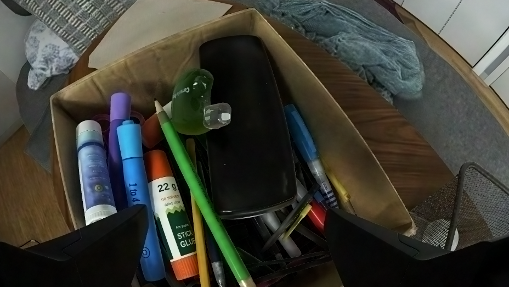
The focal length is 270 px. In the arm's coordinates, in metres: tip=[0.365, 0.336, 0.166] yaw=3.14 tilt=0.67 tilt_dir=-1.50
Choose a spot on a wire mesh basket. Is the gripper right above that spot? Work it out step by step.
Wire mesh basket: pixel (495, 181)
Going straight down, the gripper lands at: (236, 242)
Offset right in the image ≈ 0.223 m
Offset up in the image ≈ 0.023 m
Image right, in the arm's axes = (cos(yaw), sin(yaw)) = (cos(3.14), sin(3.14)) = (-1.000, 0.002)
Image up, in the arm's axes = (-sin(yaw), cos(yaw)) = (-0.002, -1.000)
Move = offset right × image right + offset up × image up = 0.223 × (-1.000, 0.002) + 0.023 × (-0.002, -1.000) = (-0.223, -0.023) m
Target = tip + move = (0.365, 0.336) + (-0.223, -0.023) = (0.142, 0.313) m
Distance to move = √((-0.223)² + (-0.023)²) = 0.224 m
Lined up (within 0.02 m)? 0.224 ≥ 0.02, so no
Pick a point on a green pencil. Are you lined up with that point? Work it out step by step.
Green pencil: pixel (237, 268)
Going straight down, the gripper lands at: (236, 242)
Offset right in the image ≈ 0.001 m
Offset up in the image ≈ -0.021 m
Image right, in the arm's axes = (cos(yaw), sin(yaw)) = (cos(3.14), sin(3.14)) = (-1.000, 0.002)
Image up, in the arm's axes = (-sin(yaw), cos(yaw)) = (-0.002, -1.000)
Move = offset right × image right + offset up × image up = 0.001 × (-1.000, 0.002) + (-0.021) × (-0.002, -1.000) = (-0.001, 0.021) m
Target = tip + move = (0.365, 0.336) + (-0.001, 0.021) = (0.364, 0.357) m
Distance to move = √((-0.001)² + 0.021²) = 0.021 m
Lined up (within 0.02 m)? 0.021 ≥ 0.02, so no
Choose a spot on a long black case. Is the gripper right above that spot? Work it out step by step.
Long black case: pixel (258, 161)
Going straight down, the gripper lands at: (236, 242)
Offset right in the image ≈ 0.014 m
Offset up in the image ≈ 0.049 m
Image right, in the arm's axes = (cos(yaw), sin(yaw)) = (cos(3.14), sin(3.14)) = (-1.000, 0.002)
Image up, in the arm's axes = (-sin(yaw), cos(yaw)) = (-0.002, -1.000)
Move = offset right × image right + offset up × image up = 0.014 × (-1.000, 0.002) + 0.049 × (-0.002, -1.000) = (-0.014, -0.049) m
Target = tip + move = (0.365, 0.336) + (-0.014, -0.049) = (0.351, 0.287) m
Distance to move = √((-0.014)² + (-0.049)²) = 0.051 m
Lined up (within 0.02 m)? 0.051 ≥ 0.02, so no
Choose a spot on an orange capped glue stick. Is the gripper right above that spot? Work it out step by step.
Orange capped glue stick: pixel (165, 209)
Going straight down, the gripper lands at: (236, 242)
Offset right in the image ≈ -0.050 m
Offset up in the image ≈ 0.018 m
Image right, in the arm's axes = (cos(yaw), sin(yaw)) = (cos(3.14), sin(3.14)) = (-1.000, 0.002)
Image up, in the arm's axes = (-sin(yaw), cos(yaw)) = (-0.002, -1.000)
Move = offset right × image right + offset up × image up = -0.050 × (-1.000, 0.002) + 0.018 × (-0.002, -1.000) = (0.050, -0.018) m
Target = tip + move = (0.365, 0.336) + (0.050, -0.018) = (0.415, 0.318) m
Distance to move = √(0.050² + (-0.018)²) = 0.053 m
Lined up (within 0.02 m)? 0.053 ≥ 0.02, so no
